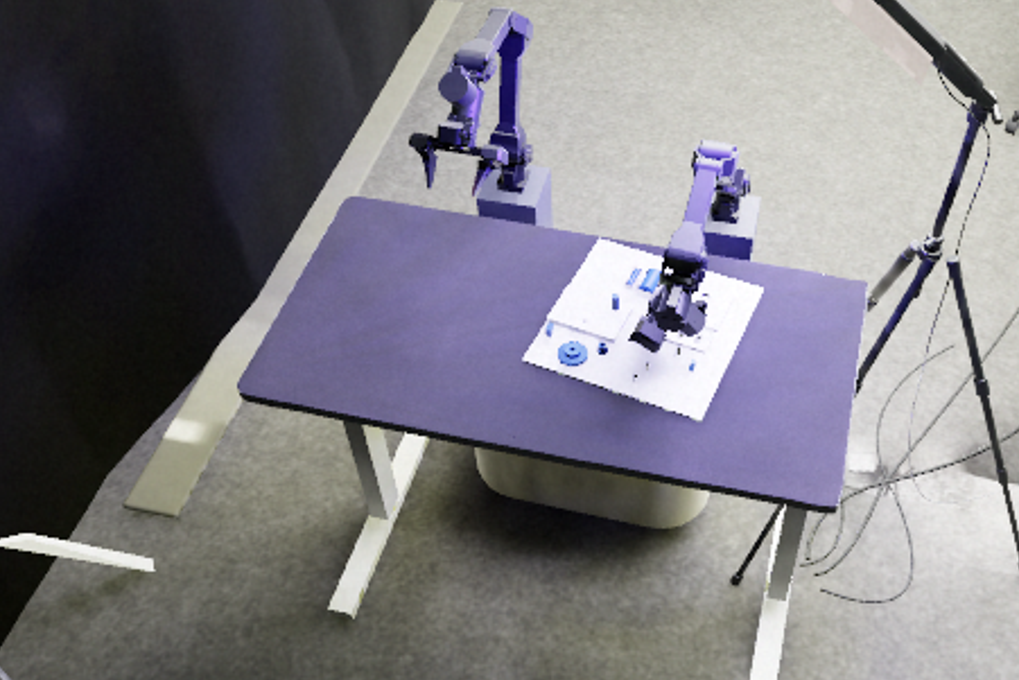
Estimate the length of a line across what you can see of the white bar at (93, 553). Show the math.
Actual span ≈ 37.9 cm
Opposite edges: (4, 538), (153, 563)
Span in the image = sqrt((153 - 4)^2 + (563 - 538)^2) = 151 px
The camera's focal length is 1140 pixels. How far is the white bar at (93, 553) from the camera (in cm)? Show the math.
Depth = focal length * actual span / span in the image = 1140 * 37.9 / 151 = 286.1 cm
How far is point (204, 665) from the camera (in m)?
2.783
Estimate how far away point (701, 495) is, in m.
2.973
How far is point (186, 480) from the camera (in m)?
3.110
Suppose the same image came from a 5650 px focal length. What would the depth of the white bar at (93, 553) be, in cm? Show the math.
Depth = focal length * actual span / span in the image = 5650 * 37.9 / 151 = 1418.1 cm
